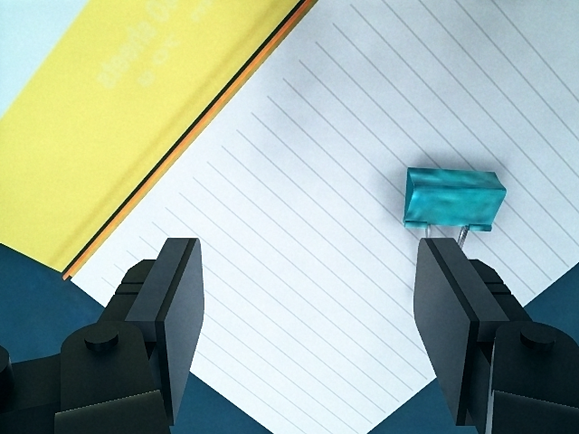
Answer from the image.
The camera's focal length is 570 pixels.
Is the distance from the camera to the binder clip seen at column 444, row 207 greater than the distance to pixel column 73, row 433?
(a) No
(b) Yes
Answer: b
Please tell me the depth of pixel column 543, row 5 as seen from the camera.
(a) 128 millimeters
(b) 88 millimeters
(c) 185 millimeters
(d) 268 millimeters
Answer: c
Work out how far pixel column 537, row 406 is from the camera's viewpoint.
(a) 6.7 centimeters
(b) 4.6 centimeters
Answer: a
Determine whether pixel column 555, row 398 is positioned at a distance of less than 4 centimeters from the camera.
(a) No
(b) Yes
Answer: a
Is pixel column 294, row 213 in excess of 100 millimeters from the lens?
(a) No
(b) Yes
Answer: b
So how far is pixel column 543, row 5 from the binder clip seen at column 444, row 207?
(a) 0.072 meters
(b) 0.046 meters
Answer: a
